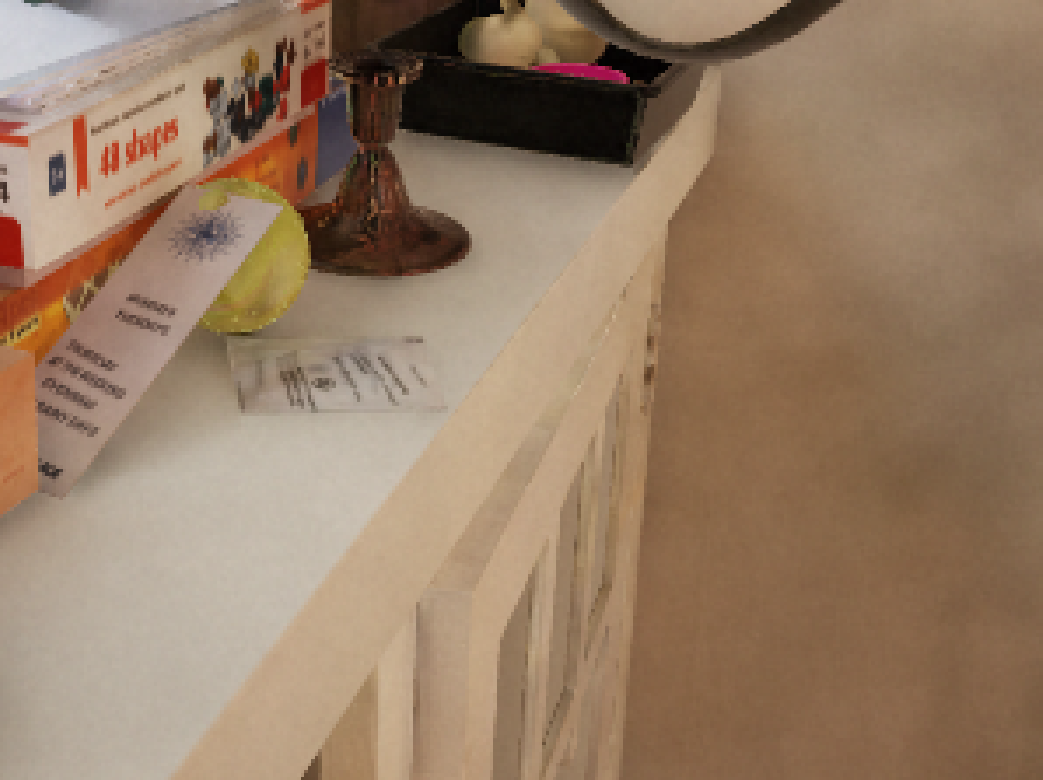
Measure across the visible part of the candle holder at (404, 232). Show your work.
Physical span ~ 10.9 cm
Edges: (350, 51), (395, 275)
Apparent span = sqrt((395 - 350)**2 + (275 - 51)**2) = 228 px
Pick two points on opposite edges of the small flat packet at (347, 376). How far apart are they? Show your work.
Physical span ~ 7.8 cm
Edges: (234, 376), (436, 376)
Apparent span = 436 - 234 = 202 px
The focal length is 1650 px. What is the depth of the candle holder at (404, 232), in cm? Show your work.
Depth = focal length * physical span / apparent span = 1650 * 10.9 / 228 = 78.9 cm
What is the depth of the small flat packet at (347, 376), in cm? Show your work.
Depth = focal length * physical span / apparent span = 1650 * 7.8 / 202 = 63.7 cm
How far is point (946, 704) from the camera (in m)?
1.222
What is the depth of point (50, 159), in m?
0.581
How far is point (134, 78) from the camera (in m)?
0.639
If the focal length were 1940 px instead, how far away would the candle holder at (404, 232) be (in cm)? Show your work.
Depth = focal length * physical span / apparent span = 1940 * 10.9 / 228 = 92.7 cm
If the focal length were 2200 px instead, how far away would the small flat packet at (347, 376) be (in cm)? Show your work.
Depth = focal length * physical span / apparent span = 2200 * 7.8 / 202 = 85.0 cm
